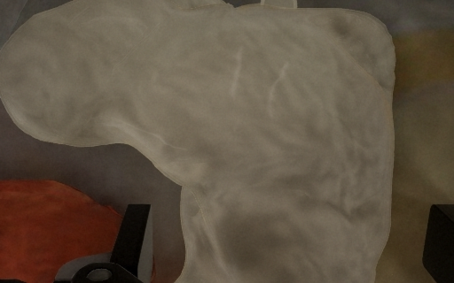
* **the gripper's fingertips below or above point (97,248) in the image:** above
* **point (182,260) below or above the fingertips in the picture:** below
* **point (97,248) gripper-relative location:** 0.065 m to the left; 0.017 m down; 0.012 m forward
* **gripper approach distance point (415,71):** 0.029 m
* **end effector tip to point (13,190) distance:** 0.090 m
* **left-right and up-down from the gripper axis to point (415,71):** 0.052 m to the right; 0.043 m up
